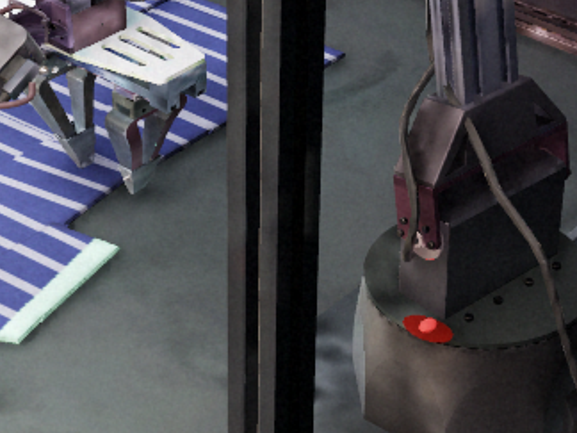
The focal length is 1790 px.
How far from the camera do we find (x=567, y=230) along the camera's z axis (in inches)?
46.23

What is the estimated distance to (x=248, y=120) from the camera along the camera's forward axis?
1.691 feet

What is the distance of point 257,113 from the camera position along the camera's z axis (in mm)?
514

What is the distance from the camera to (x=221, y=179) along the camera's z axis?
4.013ft

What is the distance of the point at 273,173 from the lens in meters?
0.512

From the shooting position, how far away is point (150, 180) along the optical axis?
122.0cm

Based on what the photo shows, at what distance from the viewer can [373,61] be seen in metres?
1.363

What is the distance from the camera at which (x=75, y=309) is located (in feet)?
3.613
